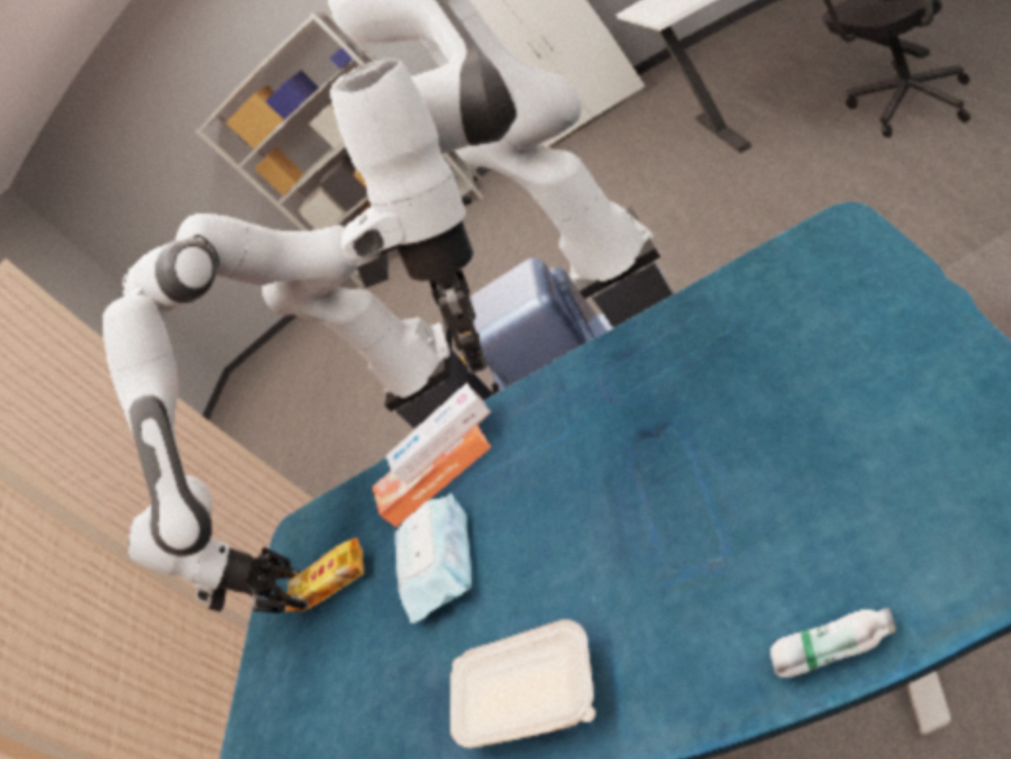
<question>Teleop here, how wide is the light blue wipes pack at pixel (433, 550) so I can set the jaws?</question>
<answer>about 110 mm</answer>
<question>Measure the straight-line distance from the white toothpaste box at pixel (458, 422) to the orange-red box at pixel (394, 499).</question>
<answer>about 177 mm</answer>
<question>What's nearer the camera in this picture, the light blue wipes pack at pixel (433, 550) or the yellow biscuit pack at pixel (330, 565)?</question>
<answer>the light blue wipes pack</answer>
<question>Give me the depth of the orange-red box at pixel (394, 499).</question>
<answer>about 1035 mm</answer>
